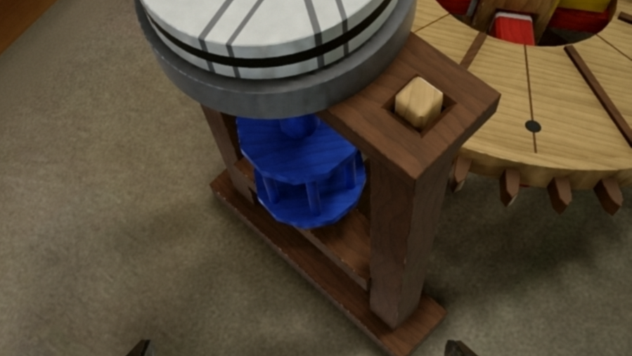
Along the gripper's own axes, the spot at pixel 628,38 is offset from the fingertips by 159 millimeters to the right, 18 millimeters up and 218 millimeters forward.
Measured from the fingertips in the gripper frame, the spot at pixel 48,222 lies 146 millimeters to the left, 107 millimeters down and 287 millimeters forward.
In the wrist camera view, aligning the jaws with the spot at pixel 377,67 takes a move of 23 millimeters to the right and 35 millimeters up.
